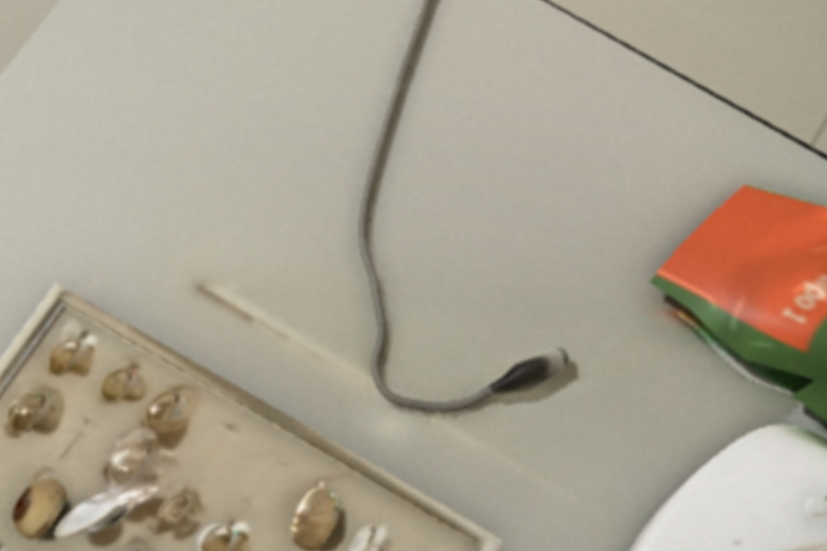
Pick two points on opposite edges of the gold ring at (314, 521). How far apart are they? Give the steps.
Real size ~ 2.3 cm
Edge pixels: (300, 548), (329, 490)
Apparent size = sqrt((329 - 300)**2 + (548 - 490)**2) = 65 px
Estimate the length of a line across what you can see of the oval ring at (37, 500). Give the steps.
Real size ~ 2.3 cm
Edge pixels: (17, 533), (58, 482)
Apparent size = sqrt((58 - 17)**2 + (533 - 482)**2) = 65 px
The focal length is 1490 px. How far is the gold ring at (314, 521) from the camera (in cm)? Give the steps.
Distance from the camera = focal length * real size / apparent size = 1490 * 2.3 / 65 = 52.7 cm
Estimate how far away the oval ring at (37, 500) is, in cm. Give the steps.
Distance from the camera = focal length * real size / apparent size = 1490 * 2.3 / 65 = 52.7 cm
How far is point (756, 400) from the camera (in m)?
0.578
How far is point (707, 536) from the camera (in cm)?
54.6
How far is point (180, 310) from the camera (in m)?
0.589
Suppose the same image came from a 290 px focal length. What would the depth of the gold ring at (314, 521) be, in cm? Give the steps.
Distance from the camera = focal length * real size / apparent size = 290 * 2.3 / 65 = 10.3 cm
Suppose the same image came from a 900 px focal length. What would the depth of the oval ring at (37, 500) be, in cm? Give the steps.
Distance from the camera = focal length * real size / apparent size = 900 * 2.3 / 65 = 31.8 cm
